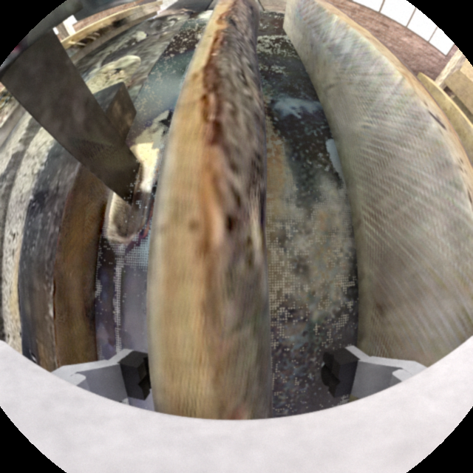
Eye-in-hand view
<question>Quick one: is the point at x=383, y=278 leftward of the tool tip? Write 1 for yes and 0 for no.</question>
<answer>0</answer>
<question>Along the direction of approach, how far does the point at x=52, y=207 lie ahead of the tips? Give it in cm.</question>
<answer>3.2 cm ahead.</answer>
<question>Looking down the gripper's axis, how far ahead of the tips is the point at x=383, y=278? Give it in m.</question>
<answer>Roughly 0.037 m.</answer>
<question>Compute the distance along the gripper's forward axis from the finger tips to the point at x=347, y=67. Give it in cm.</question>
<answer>2.3 cm from the fingertips.</answer>
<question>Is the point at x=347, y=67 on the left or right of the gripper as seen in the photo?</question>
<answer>Going by the photo, right.</answer>
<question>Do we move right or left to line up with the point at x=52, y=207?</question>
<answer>Confirmed: left.</answer>
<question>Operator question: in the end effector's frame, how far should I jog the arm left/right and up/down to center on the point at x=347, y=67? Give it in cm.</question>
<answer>You'd move 10.7 cm right and 23.0 cm up.</answer>
